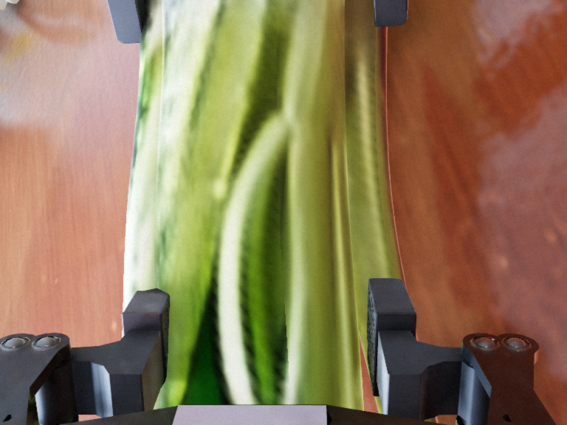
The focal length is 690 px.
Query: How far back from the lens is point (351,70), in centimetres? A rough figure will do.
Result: approx. 18 cm
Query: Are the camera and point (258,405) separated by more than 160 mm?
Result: nope
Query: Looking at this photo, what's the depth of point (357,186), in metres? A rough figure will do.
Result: approx. 0.16 m
